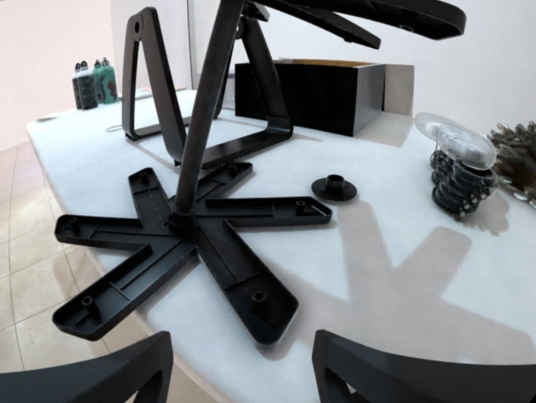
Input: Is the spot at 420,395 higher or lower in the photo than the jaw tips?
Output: lower
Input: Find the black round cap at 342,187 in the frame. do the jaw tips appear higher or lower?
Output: lower
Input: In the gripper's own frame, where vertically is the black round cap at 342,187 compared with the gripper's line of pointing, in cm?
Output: 4.1 centimeters up
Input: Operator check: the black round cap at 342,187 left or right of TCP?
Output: right
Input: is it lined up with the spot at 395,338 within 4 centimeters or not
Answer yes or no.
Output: no
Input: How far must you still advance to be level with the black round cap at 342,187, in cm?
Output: 17.8 centimeters
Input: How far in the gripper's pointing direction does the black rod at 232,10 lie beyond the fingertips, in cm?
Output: 6.8 centimeters
